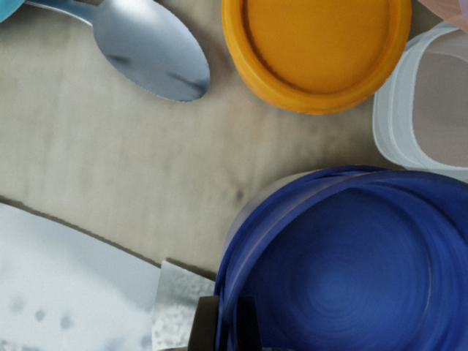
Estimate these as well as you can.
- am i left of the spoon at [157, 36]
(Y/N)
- N
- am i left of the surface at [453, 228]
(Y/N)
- Y
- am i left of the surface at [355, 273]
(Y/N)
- Y
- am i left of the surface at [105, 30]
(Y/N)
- N
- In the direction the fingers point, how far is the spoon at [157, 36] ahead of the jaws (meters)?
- approx. 0.048 meters
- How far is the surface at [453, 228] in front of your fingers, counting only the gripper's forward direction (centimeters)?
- approx. 1.4 centimeters
